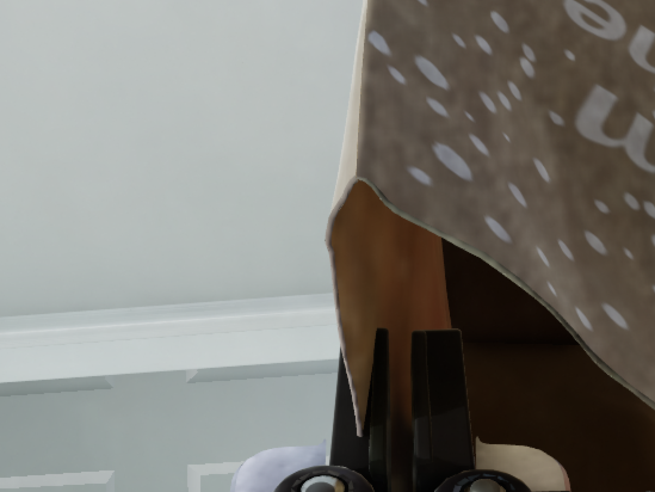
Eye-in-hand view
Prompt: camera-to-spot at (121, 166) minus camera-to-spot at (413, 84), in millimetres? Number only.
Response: 632

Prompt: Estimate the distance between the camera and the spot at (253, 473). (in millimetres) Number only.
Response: 149

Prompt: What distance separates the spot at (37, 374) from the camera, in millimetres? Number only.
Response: 915

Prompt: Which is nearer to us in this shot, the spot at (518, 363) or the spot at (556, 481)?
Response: spot at (556, 481)

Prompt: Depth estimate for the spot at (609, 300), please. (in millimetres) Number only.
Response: 163

